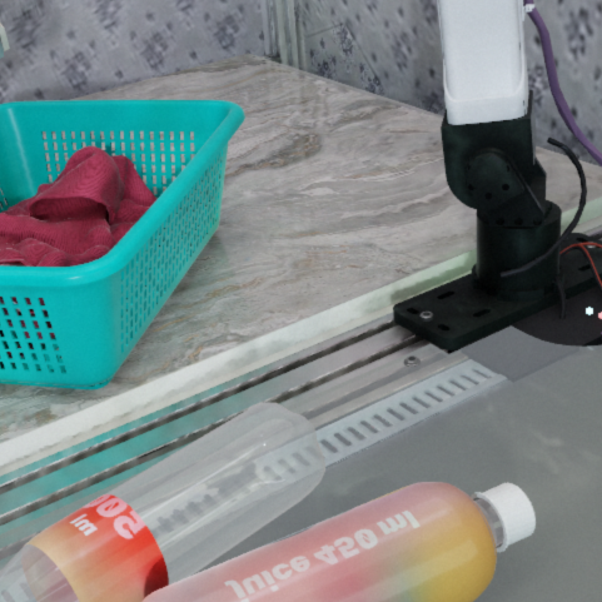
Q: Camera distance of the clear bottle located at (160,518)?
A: 53.7 cm
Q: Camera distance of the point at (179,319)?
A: 84.5 cm
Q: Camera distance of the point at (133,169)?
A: 99.3 cm
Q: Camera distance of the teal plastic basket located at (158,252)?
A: 80.5 cm
